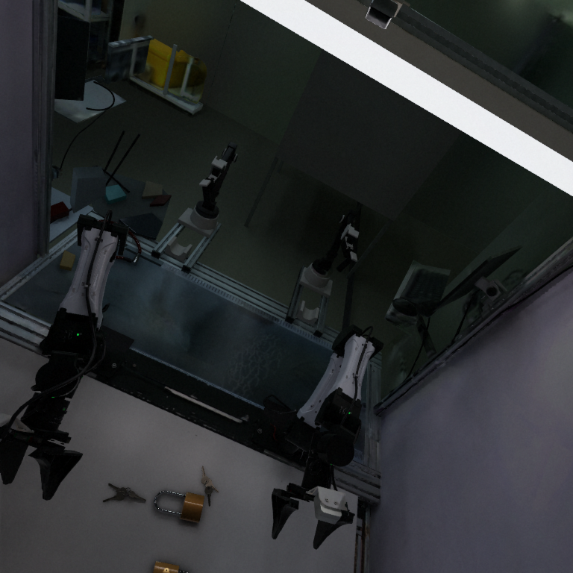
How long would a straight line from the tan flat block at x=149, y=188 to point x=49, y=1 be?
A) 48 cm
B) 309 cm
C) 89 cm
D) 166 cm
C
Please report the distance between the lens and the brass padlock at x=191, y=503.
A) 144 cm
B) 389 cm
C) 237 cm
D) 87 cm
D
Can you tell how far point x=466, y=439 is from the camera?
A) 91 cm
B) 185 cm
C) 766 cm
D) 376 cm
A
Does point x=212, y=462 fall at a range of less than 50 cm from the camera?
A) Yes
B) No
B
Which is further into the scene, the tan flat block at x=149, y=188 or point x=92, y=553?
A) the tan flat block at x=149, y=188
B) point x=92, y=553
A
